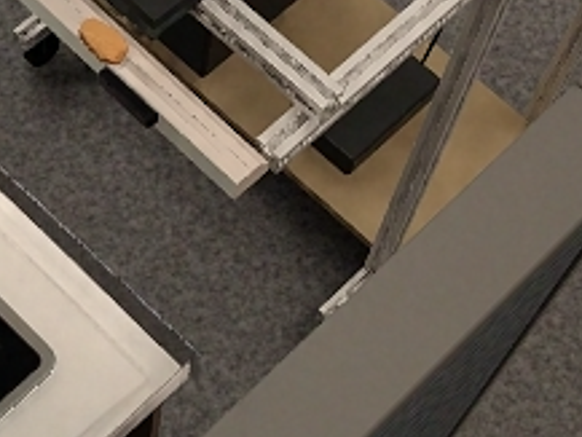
What's the camera depth reading for the spot at pixel (301, 46)?
a: 158.7 cm
b: 107.7 cm
c: 73.2 cm
Answer:
a
The spot at pixel (301, 46) to the spot at pixel (494, 430), how far?
a: 92.6 cm
b: 64.1 cm
c: 44.4 cm
d: 30.7 cm
Answer:
c
How far from the camera would you say the spot at pixel (215, 22) is?
a: 93.9 cm
b: 49.6 cm
Answer:
a
How far is the spot at pixel (307, 213) to the spot at pixel (73, 376)?
a: 80.5 cm
b: 168.0 cm
c: 731.7 cm
d: 350.6 cm
Answer:
a
What's the spatial distance between the spot at pixel (215, 22) and the spot at pixel (462, 92)?
a: 20.7 cm
b: 30.0 cm
c: 43.4 cm
d: 63.0 cm
Answer:
b
Which is nearest the camera out of the spot at pixel (462, 92) and the spot at pixel (494, 430)?
a: the spot at pixel (494, 430)
b: the spot at pixel (462, 92)
Answer:
b
what's the gap in depth from the spot at pixel (575, 178) to the spot at pixel (307, 213)
a: 153.7 cm
b: 98.9 cm
Answer:
b
Quick one: depth of the spot at pixel (73, 376)?
a: 81.1 cm
b: 45.7 cm
c: 255.8 cm
d: 144.0 cm
Answer:
a
